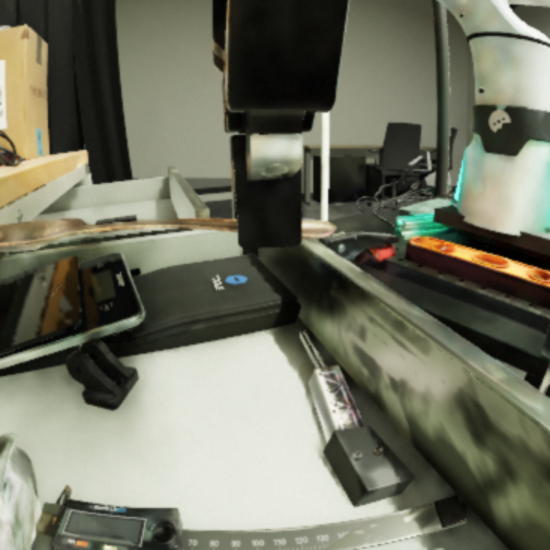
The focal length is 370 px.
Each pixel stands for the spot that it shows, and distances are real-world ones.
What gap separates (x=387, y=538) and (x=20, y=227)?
8.60 inches

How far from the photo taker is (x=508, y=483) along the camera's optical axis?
12.8 centimetres

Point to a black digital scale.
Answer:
(83, 300)

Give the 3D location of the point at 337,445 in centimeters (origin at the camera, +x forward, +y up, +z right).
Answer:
(18.6, -9.4, 3.4)

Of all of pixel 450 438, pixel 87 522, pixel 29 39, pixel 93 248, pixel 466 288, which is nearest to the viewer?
pixel 87 522

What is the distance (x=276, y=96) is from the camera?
0.08 metres

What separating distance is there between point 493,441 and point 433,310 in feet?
0.57

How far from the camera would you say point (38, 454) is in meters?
0.18

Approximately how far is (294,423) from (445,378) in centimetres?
10.0

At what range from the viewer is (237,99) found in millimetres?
79

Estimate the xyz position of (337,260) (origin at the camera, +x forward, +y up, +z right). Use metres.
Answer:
(0.284, 0.011, 0.049)

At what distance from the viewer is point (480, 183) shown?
0.37 m

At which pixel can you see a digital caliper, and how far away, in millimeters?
(84, 528), 128 millimeters

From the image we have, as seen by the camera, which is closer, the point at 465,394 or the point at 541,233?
the point at 465,394

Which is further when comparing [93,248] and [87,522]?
[93,248]

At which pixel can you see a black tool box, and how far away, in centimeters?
(237,292), 33.5 centimeters

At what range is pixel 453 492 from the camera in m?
0.16

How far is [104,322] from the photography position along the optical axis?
0.881 ft

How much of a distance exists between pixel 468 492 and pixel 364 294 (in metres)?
0.14

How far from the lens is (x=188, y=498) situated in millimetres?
167

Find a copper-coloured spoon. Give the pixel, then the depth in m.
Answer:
(42, 231), 0.139 m
